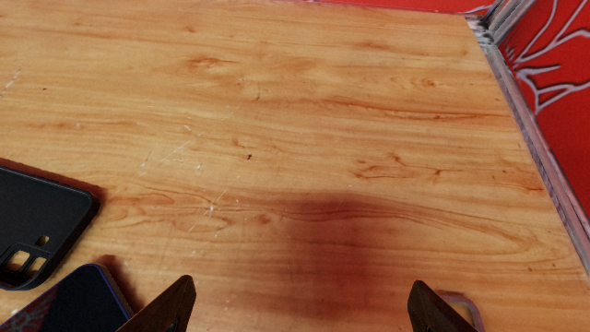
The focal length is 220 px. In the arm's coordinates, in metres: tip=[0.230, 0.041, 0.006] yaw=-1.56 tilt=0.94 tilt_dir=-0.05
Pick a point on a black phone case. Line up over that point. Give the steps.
Black phone case: pixel (34, 194)
Going straight down, the gripper lands at: (292, 287)
Offset right in the image ~ -0.220 m
Offset up in the image ~ 0.065 m
Image right, in the arm's axes = (cos(yaw), sin(yaw)) = (cos(-1.56), sin(-1.56)) = (0.011, -1.000)
Image up, in the arm's axes = (-sin(yaw), cos(yaw)) = (1.000, 0.011)
Move = offset right * image right + offset up * image up = -0.220 * (0.011, -1.000) + 0.065 * (1.000, 0.011) = (0.063, 0.221) m
Goal = tip + move = (0.230, 0.041) + (0.063, 0.221) = (0.293, 0.262) m
Distance to move = sqrt(0.063**2 + 0.221**2) = 0.230 m
Lined up before moving (within 0.02 m)? 0.230 >= 0.02, so no
